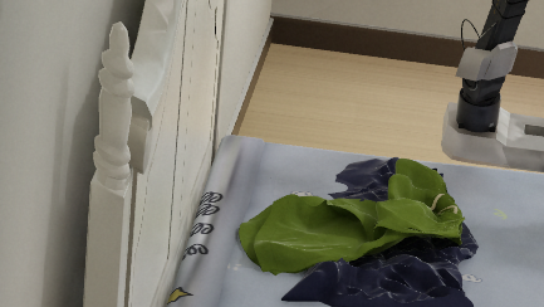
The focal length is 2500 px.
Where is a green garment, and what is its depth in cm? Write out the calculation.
Location: (305, 220)
Endpoints: (238, 234), (453, 197)
Size in the image = √((453 - 238)² + (234 - 197)²) = 218 px
True size ≈ 39.8 cm
Distance from the camera = focal length · true size / size in the image = 2500 · 39.8 / 218 = 456.4 cm
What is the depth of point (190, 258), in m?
4.239
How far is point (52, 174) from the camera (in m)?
3.287
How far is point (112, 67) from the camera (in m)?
3.284
